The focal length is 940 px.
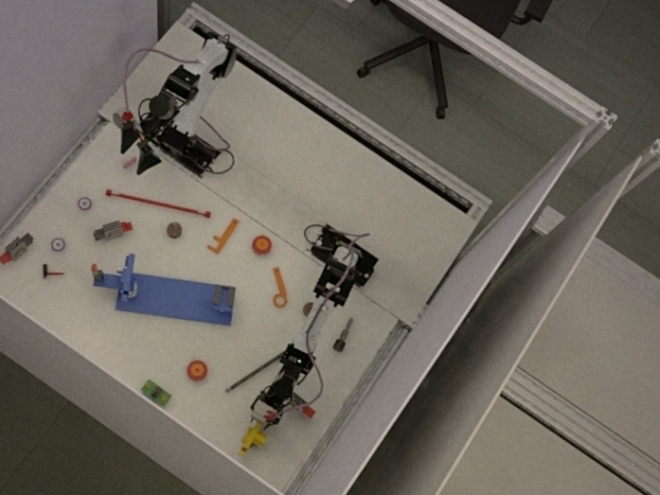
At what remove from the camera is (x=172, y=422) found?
5.953 feet

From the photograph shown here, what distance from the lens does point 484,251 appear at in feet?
8.02

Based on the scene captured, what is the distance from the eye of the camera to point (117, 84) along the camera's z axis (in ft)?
9.67

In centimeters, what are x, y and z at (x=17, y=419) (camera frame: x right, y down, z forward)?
(-112.7, 62.2, 332.9)

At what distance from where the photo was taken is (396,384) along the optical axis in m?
2.23

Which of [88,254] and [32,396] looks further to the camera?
[32,396]

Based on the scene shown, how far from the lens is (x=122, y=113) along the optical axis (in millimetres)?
2428

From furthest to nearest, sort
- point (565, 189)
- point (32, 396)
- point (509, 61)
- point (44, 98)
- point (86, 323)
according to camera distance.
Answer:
point (565, 189), point (32, 396), point (86, 323), point (44, 98), point (509, 61)

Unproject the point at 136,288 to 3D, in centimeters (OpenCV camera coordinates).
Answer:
(-56.5, 11.9, 272.6)

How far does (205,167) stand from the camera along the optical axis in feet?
9.50

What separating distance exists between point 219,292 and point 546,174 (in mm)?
982

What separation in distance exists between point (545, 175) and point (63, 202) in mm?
1429

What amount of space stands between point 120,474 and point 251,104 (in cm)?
140.3

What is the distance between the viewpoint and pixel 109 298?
9.044 ft

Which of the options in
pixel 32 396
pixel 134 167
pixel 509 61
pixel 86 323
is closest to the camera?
pixel 509 61

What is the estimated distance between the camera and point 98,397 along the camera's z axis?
227.7cm

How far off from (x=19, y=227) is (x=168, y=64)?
28.00 inches

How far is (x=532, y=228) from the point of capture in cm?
307.7

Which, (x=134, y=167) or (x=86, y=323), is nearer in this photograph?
(x=86, y=323)

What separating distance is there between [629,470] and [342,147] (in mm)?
1314

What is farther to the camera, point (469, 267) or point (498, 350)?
point (469, 267)

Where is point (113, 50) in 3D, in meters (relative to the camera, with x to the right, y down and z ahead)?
(-0.637, -0.580, 2.743)

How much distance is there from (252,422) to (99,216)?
0.78 m
